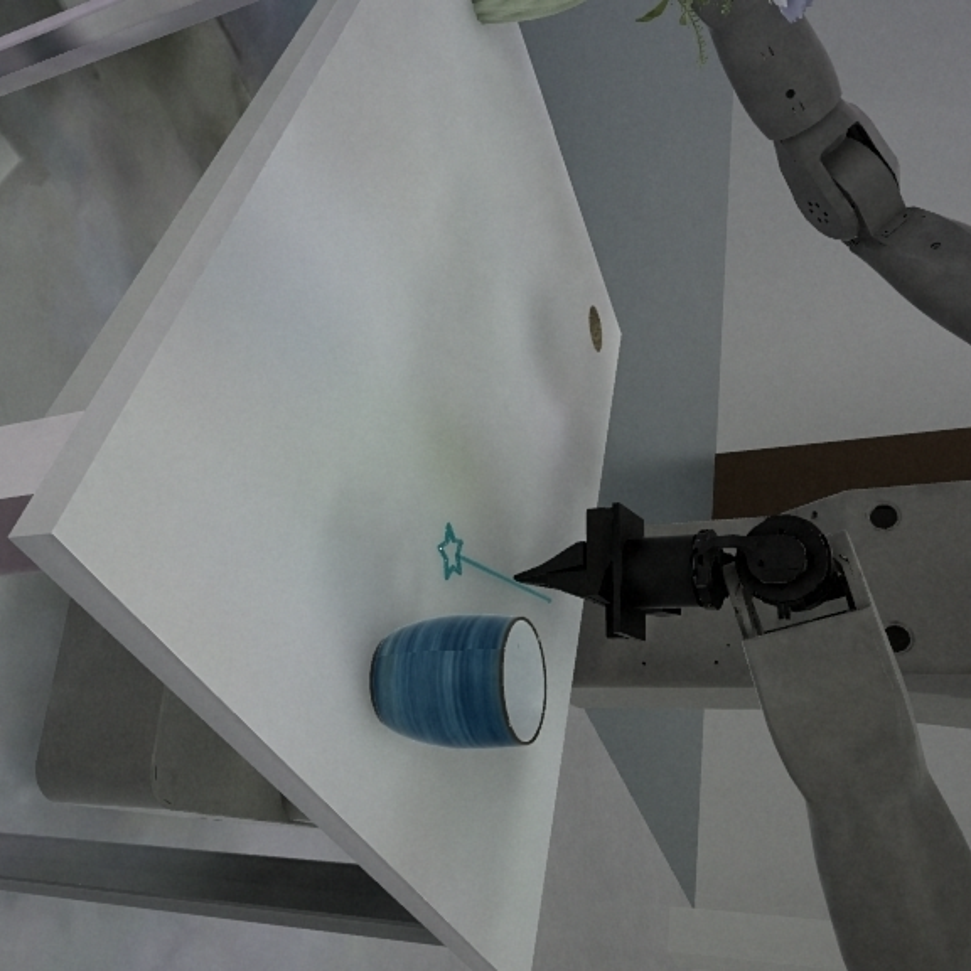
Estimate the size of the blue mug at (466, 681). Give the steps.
Real size ≈ 11.3 cm
Opposite edges: (369, 681), (545, 681)
Size in pixels = 545 - 369 = 176 px
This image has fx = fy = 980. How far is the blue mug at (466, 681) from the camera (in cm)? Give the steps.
Depth = focal length · real size / size in pixels = 980 · 11.3 / 176 = 62.9 cm
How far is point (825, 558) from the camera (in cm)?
69.1
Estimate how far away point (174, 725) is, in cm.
120.3
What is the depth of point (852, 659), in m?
0.671
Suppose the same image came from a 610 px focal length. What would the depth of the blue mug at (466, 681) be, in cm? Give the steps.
Depth = focal length · real size / size in pixels = 610 · 11.3 / 176 = 39.2 cm
